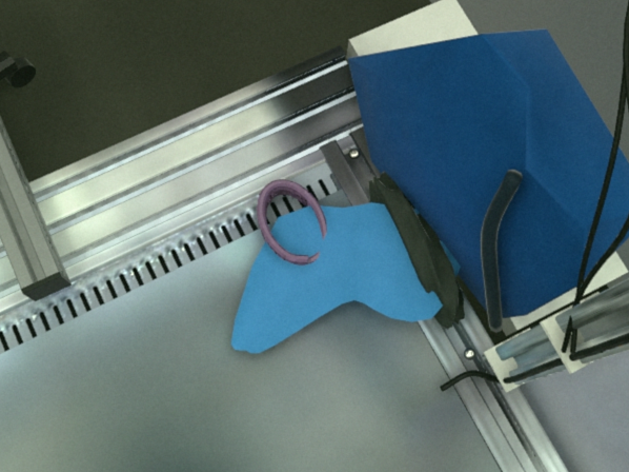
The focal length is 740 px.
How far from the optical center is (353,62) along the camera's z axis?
2.010ft

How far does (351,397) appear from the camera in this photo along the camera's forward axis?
55.7 centimetres

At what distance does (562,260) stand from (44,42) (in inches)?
51.71

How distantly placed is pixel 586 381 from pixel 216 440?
0.265 meters

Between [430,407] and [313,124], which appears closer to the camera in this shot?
[430,407]

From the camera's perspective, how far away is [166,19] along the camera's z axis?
1507 mm

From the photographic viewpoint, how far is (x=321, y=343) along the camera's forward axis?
0.568m

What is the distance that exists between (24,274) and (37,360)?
0.067m

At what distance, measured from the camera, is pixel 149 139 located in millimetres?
612

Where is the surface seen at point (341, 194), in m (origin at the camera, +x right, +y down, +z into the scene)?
(0.022, -0.034, 0.604)

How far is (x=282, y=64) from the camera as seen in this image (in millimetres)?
1488

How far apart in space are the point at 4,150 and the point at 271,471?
31.7 centimetres

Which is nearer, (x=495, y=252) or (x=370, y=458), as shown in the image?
(x=495, y=252)

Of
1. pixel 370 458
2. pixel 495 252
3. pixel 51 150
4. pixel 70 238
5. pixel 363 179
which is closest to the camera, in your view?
pixel 495 252

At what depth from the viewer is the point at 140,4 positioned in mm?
1515

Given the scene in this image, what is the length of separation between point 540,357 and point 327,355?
160 mm

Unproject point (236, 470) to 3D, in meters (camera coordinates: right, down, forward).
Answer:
(-0.057, 0.171, 0.539)

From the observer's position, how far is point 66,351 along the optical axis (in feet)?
1.832

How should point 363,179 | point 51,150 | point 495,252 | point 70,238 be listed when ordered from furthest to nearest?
point 51,150 → point 363,179 → point 70,238 → point 495,252

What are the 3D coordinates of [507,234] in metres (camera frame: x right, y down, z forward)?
(0.122, -0.001, 0.467)

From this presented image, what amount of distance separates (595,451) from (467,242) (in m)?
0.181

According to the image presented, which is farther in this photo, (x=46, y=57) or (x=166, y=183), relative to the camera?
(x=46, y=57)

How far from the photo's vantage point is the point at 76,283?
577 millimetres
